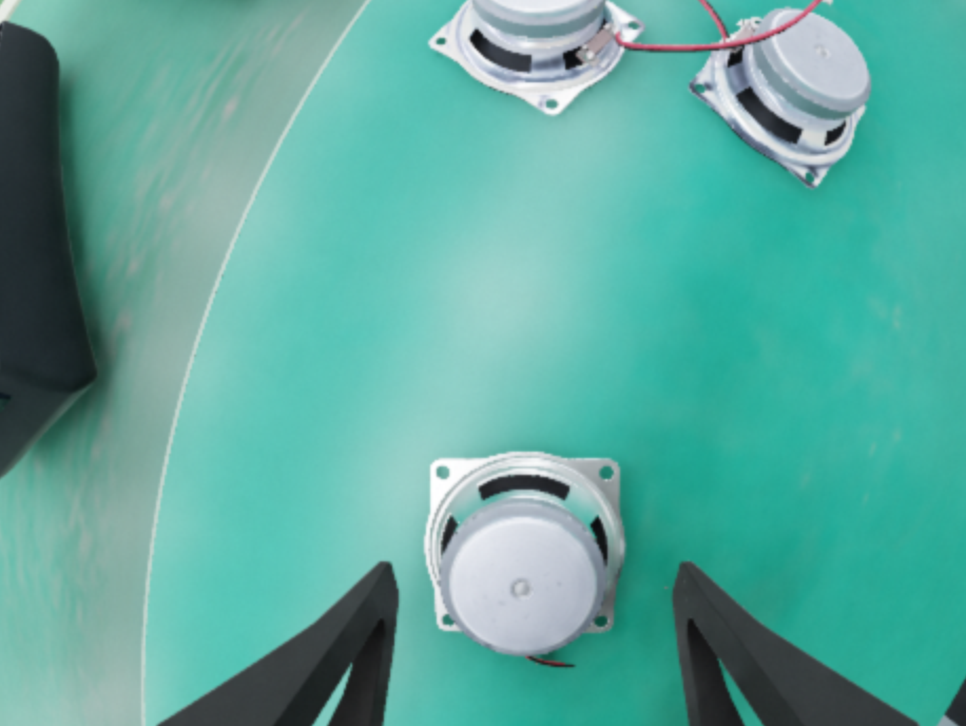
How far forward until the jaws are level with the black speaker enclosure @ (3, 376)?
about 8 millimeters
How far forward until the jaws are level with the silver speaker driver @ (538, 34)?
about 86 millimeters
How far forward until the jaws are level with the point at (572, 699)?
about 5 millimeters
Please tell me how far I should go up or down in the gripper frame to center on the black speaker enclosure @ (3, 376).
up by 59 millimeters
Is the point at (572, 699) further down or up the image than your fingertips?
down
